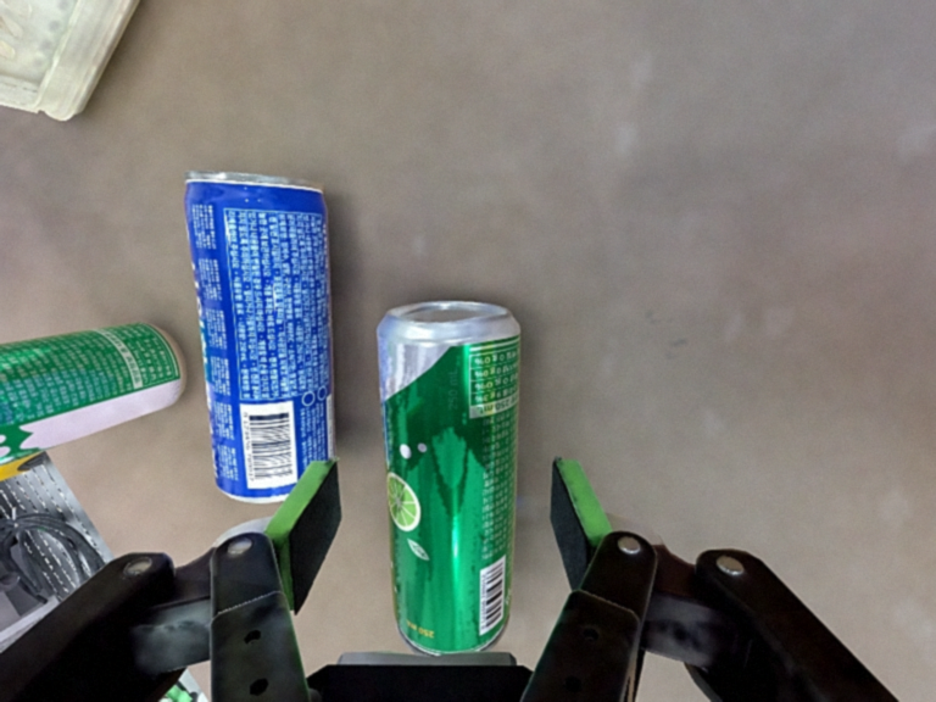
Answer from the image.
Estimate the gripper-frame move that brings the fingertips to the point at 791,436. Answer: 12.2cm to the right; 1.1cm up; 0.8cm forward.
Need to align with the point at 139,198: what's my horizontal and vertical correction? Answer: 17.4cm to the left; 10.3cm up.
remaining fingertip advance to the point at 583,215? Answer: Roughly 3.4cm.
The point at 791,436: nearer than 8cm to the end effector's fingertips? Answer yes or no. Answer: No.
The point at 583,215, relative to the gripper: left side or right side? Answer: Right.
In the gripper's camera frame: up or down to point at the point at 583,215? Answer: Up.
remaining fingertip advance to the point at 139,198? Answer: Roughly 11.6cm.
